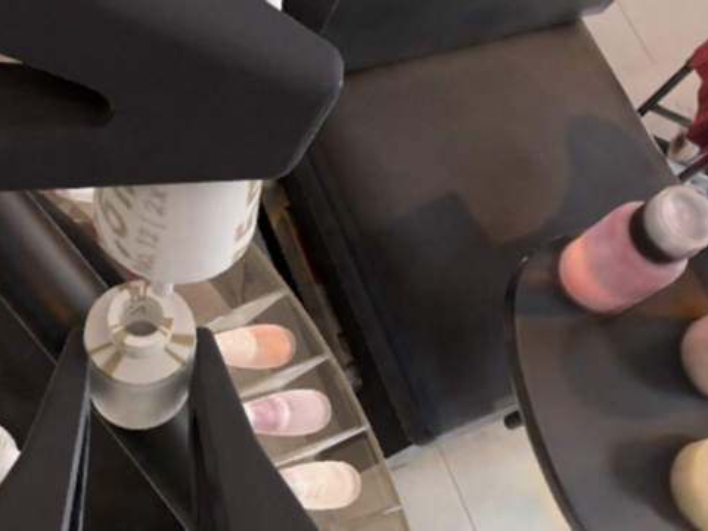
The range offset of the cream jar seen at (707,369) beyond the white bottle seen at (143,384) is 44 cm.
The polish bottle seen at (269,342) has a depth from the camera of 40 cm.
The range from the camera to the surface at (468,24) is 88 cm.
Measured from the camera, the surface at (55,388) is 13 cm away.
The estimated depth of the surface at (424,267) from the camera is 80 cm.
